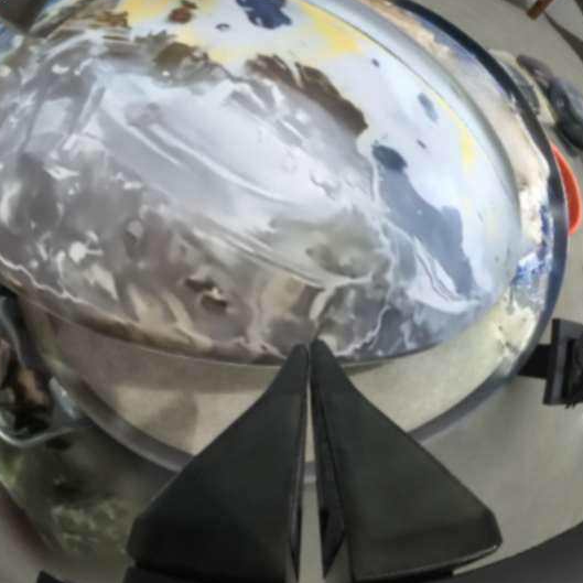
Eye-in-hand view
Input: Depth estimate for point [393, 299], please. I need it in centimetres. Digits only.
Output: 13.5
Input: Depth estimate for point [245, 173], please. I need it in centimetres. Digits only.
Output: 9.9
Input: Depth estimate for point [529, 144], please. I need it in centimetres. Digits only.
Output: 25.2
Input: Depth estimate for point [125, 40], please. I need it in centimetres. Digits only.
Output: 7.9
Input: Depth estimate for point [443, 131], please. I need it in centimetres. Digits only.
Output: 14.5
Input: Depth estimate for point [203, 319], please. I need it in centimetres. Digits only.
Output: 10.5
